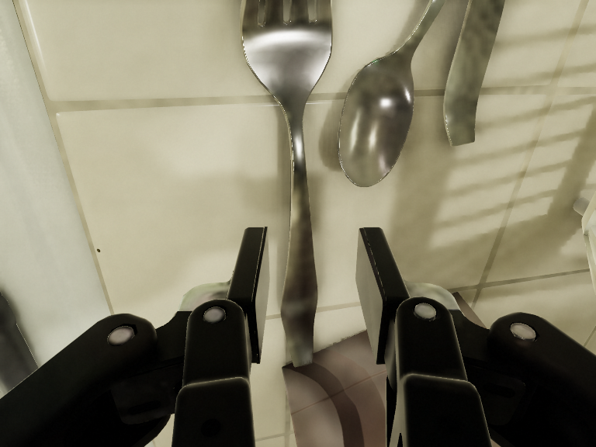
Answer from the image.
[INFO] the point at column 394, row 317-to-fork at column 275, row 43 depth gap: 38 mm
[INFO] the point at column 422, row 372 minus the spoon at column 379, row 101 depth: -80 mm
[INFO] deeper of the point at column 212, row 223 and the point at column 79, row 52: The point at column 212, row 223
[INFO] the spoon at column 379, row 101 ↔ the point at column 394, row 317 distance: 90 mm
